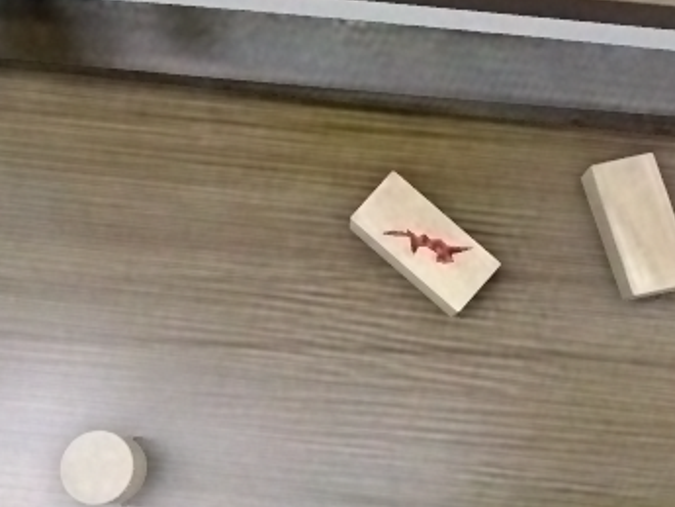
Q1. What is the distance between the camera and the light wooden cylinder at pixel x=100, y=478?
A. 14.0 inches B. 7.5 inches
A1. A

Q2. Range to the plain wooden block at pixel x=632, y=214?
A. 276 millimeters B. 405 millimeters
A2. B

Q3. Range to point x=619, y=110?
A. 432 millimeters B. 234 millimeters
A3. A

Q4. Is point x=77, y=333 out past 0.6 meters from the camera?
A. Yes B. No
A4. B

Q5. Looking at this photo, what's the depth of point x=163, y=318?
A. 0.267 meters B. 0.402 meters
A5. B

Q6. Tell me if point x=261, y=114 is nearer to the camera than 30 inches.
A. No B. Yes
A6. B

